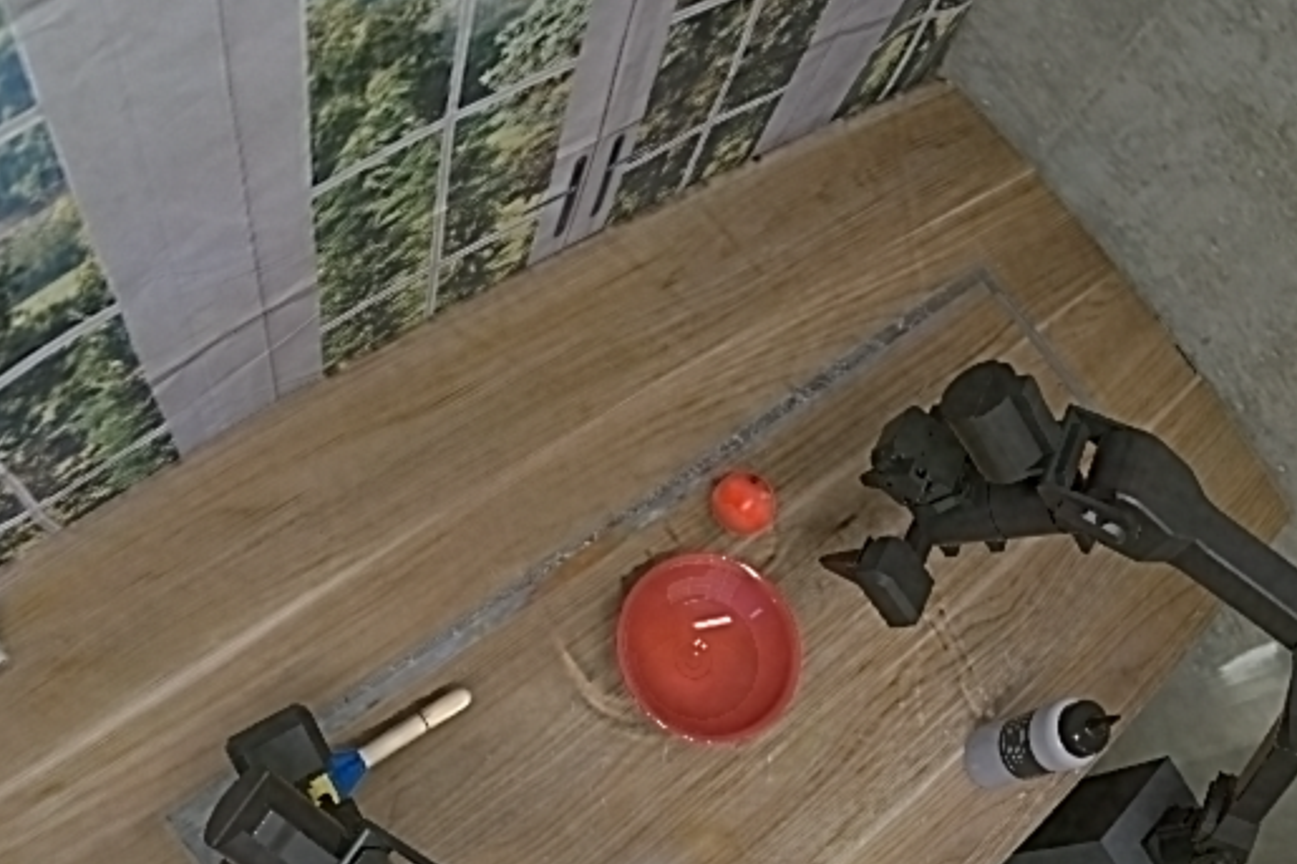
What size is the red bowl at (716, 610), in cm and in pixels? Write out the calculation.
Real size ≈ 16.4 cm
Opposite edges: (639, 579), (778, 717)
Size in pixels = √((778 − 639)² + (717 − 579)²) = 196 px
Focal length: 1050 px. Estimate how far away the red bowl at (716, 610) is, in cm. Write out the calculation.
Distance from the camera = focal length × real size / size in pixels = 1050 × 16.4 / 196 = 87.9 cm
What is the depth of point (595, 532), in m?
0.94
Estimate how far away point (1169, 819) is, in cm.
90.1
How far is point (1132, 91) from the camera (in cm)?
101.8
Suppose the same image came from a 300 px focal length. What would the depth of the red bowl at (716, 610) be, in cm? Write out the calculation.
Distance from the camera = focal length × real size / size in pixels = 300 × 16.4 / 196 = 25.1 cm
